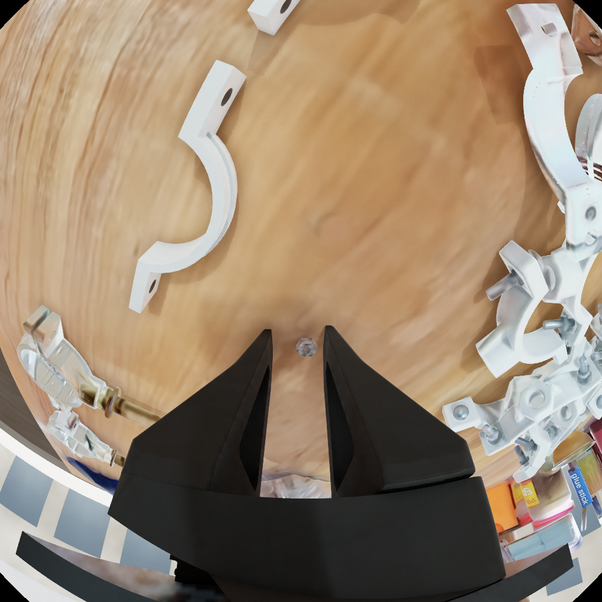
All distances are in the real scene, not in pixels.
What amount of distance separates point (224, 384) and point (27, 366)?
0.574 ft

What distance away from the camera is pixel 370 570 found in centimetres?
2.8

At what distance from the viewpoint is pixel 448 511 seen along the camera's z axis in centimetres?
3.3

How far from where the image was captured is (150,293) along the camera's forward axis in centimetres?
9.4

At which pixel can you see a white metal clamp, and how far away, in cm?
(52, 348), 11.1 cm

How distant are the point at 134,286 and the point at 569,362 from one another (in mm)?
216

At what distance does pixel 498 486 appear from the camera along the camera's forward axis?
33.1 cm

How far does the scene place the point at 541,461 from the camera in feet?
0.361

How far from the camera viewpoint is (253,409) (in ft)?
0.320

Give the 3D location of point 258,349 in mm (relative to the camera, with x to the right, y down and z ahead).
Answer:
(-14, 16, 92)

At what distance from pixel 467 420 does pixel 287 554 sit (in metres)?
0.148

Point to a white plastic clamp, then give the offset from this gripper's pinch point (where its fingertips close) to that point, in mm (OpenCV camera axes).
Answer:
(149,271), offset (-48, -25, -36)

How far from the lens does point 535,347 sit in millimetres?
107

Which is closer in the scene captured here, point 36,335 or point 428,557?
point 428,557

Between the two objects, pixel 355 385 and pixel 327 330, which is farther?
pixel 327 330

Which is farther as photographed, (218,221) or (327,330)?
(327,330)

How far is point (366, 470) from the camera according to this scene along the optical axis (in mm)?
46

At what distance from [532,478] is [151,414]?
526 mm

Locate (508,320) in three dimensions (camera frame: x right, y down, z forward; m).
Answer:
(0.089, 0.008, 0.097)
